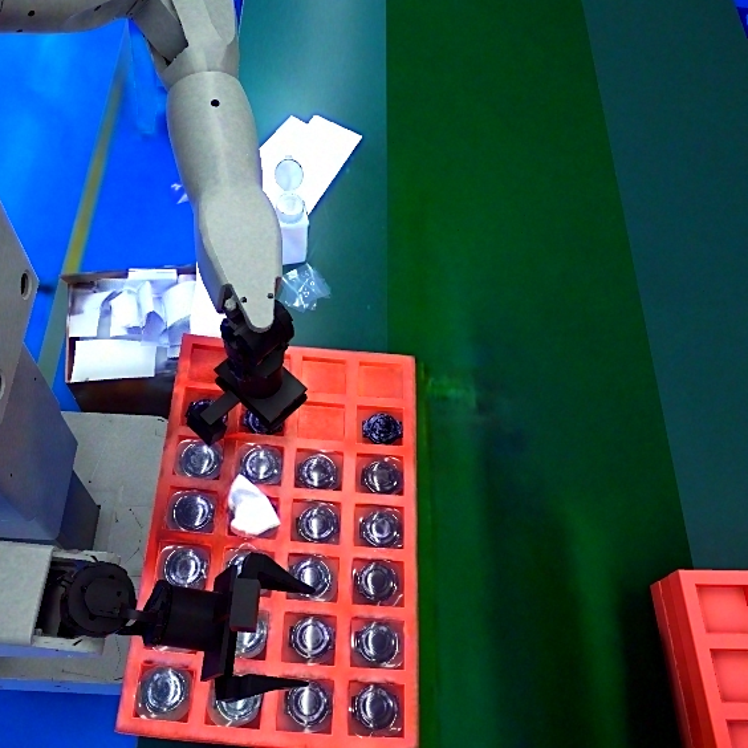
Jaw opening for the round watch at <385, 470>?
[a] 0.066 meters
[b] 0.132 meters
a

What is the distance between the camera and the round watch at <385, 470>?
[a] 0.512 meters
[b] 2.235 meters
[c] 1.070 meters
[d] 4.670 meters
c

Checking: how far is the red tray at <374, 385> from my camera right now?
[a] 2.326 meters
[b] 9.498 meters
[c] 1.151 meters
[d] 4.701 meters
c

Looking at this photo, what's the depth of the dark round watch at <387, 426>?
[a] 1.104 meters
[b] 0.718 meters
a

